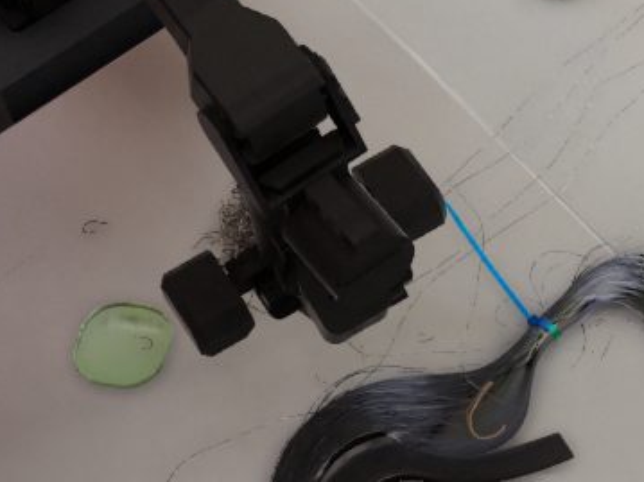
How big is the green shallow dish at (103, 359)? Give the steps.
True size: about 6.7 cm
Opposite edges: (77, 338), (168, 351)
Size in the image = sqrt((168 - 77)^2 + (351 - 338)^2) = 92 px
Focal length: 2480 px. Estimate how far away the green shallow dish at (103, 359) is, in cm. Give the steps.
Distance = focal length * true size / size in the image = 2480 * 6.7 / 92 = 180.6 cm
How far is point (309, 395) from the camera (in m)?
1.685
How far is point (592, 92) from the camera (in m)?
1.805
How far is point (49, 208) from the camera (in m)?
1.799
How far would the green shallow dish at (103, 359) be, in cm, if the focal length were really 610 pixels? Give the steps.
Distance = focal length * true size / size in the image = 610 * 6.7 / 92 = 44.4 cm
